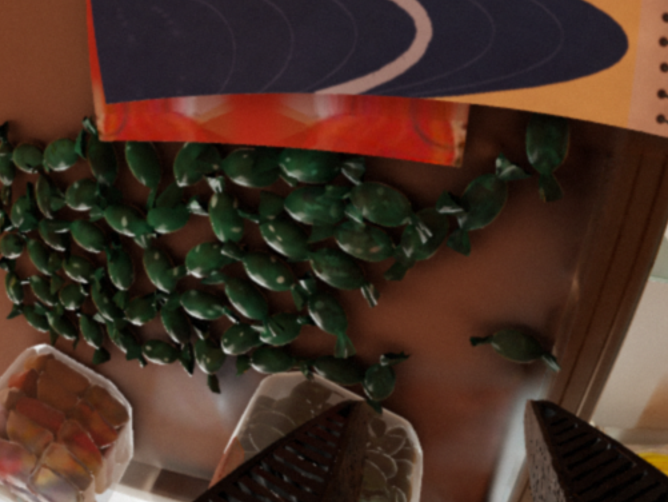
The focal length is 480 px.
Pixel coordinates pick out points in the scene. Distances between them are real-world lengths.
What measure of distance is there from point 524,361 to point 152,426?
0.938 feet

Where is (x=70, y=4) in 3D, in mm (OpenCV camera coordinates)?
(-138, -124, 196)

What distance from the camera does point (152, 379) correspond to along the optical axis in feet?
1.024

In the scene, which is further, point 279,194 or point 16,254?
point 16,254

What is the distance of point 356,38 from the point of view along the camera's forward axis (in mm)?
136

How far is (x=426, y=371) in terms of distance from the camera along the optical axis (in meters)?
0.248

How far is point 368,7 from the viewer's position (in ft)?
0.427

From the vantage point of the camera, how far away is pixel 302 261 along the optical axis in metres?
0.223

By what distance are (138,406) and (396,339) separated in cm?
22.0

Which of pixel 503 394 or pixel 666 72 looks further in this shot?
pixel 503 394

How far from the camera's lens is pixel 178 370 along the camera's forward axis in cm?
29.9

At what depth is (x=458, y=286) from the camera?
8.55 inches

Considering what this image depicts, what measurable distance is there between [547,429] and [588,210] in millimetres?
132

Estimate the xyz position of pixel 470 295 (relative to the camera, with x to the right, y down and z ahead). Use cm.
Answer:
(6.4, 2.1, 21.8)

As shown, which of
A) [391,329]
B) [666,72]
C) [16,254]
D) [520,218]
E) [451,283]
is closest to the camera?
[666,72]

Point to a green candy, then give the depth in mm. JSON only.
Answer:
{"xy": [494, 194], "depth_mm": 180}

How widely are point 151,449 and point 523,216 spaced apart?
13.63 inches

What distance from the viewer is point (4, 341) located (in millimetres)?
350
